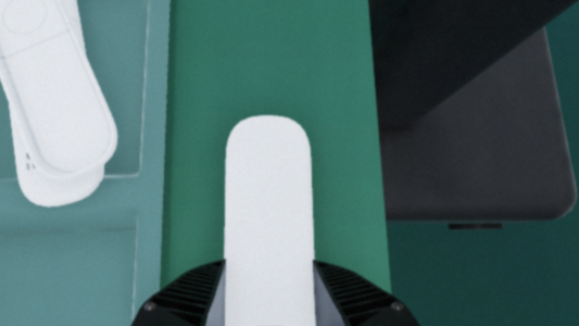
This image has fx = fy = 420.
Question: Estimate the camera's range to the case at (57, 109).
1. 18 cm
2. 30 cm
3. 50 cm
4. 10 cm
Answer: 1. 18 cm

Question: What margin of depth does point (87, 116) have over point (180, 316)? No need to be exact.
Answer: 4 cm

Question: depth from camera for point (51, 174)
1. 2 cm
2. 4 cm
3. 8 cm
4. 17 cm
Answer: 4. 17 cm

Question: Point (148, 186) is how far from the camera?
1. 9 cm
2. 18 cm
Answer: 2. 18 cm

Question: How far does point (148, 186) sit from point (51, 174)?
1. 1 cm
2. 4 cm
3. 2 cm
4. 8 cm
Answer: 2. 4 cm

